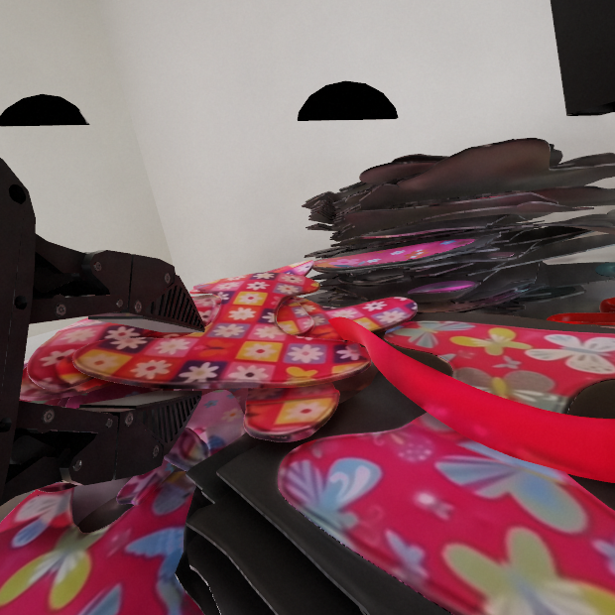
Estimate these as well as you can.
What distance is pixel x=224, y=34 from the camera at?
Answer: 117.2 cm.
What's the distance from my viewpoint to pixel x=222, y=488?
Answer: 14.0 cm.
Where along the depth axis is pixel x=141, y=519, counting from the camera?
Answer: 16.1 cm.
